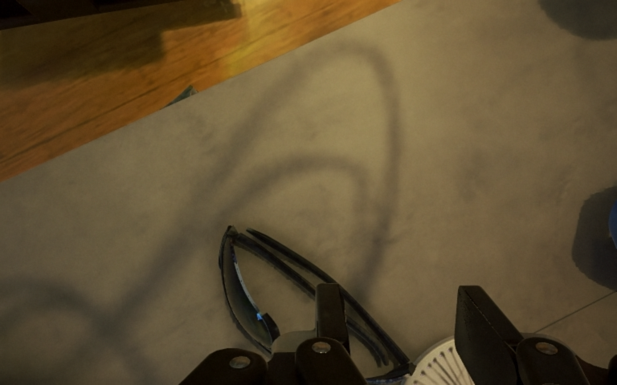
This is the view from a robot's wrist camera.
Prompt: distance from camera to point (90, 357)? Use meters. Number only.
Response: 0.311

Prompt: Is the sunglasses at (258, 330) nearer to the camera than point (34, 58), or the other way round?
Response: sunglasses at (258, 330)

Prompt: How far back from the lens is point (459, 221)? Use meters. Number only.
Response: 0.327

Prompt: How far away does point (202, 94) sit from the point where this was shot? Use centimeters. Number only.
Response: 31.6

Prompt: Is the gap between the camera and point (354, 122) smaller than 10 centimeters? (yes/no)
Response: No

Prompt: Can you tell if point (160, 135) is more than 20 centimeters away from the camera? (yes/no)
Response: Yes

